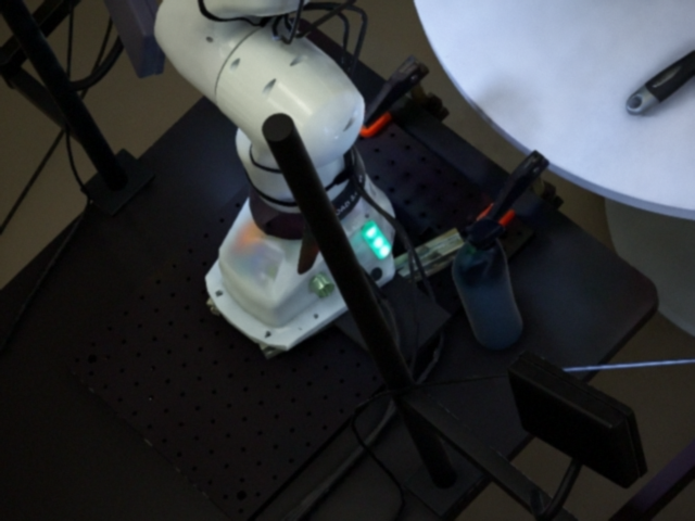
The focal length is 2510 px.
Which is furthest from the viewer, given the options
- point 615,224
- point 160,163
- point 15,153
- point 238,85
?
point 15,153

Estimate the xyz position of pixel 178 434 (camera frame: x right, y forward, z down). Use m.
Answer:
(-0.184, 2.743, 0.190)

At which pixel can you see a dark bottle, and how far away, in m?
(500, 329), 2.674 m

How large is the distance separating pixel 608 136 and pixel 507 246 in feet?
0.692

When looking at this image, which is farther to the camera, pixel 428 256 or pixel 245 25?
pixel 428 256

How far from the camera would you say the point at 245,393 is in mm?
2748

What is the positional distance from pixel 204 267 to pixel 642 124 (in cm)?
52.5

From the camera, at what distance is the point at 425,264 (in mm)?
2743

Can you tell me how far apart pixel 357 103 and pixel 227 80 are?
5.12 inches

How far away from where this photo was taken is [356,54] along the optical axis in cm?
253.6

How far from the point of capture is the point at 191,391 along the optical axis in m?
2.764

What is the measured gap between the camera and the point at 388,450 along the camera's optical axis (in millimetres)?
2690

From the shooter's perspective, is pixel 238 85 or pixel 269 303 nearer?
pixel 238 85

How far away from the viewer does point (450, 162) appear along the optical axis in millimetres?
2842

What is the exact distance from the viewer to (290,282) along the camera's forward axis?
2684 mm

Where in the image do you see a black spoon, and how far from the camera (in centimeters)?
(653, 87), 286.6 centimeters

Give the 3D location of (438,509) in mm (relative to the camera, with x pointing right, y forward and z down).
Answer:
(95, 2634, 261)

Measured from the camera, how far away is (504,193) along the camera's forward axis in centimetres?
276.1

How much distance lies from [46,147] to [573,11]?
123.2 cm
